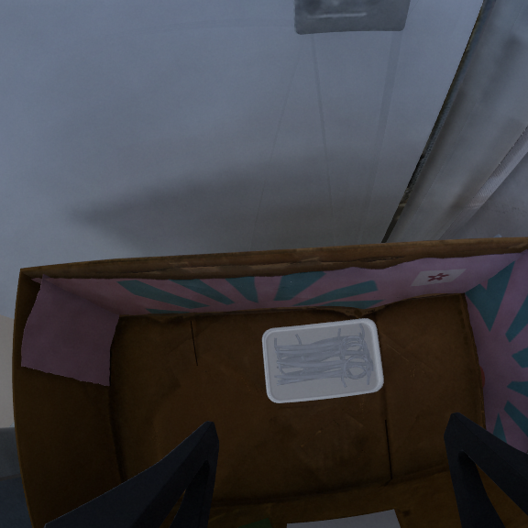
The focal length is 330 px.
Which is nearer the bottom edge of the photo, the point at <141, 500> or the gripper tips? The point at <141, 500> is closer to the bottom edge than the gripper tips.
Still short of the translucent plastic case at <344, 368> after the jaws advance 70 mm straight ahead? yes
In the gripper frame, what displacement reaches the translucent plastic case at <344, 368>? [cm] Measured from the fingertips in the tool frame, the translucent plastic case at <344, 368> lies 1.4 cm to the right, 4.3 cm down and 9.6 cm forward.
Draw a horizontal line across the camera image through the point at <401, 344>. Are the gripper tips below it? Yes.
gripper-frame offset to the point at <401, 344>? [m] The hand-frame displacement from the fingertips to the point at <401, 344> is 0.060 m to the right, 0.042 m down and 0.122 m forward.
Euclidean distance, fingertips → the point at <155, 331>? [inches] Measured from the fingertips, the point at <155, 331> is 7.4 in away.
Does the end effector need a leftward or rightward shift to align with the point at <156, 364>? From the hand's current position, the point at <156, 364> is to the left.
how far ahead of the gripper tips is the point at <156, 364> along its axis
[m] Along the tool axis, the point at <156, 364> sits beyond the tool tip by 0.110 m.
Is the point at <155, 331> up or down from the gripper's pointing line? In the gripper frame, the vertical direction toward the point at <155, 331> is down.
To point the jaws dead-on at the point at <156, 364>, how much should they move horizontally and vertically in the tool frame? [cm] Aligning the claw with the point at <156, 364> in the gripper's frame takes 13.1 cm to the left and 5.8 cm down.
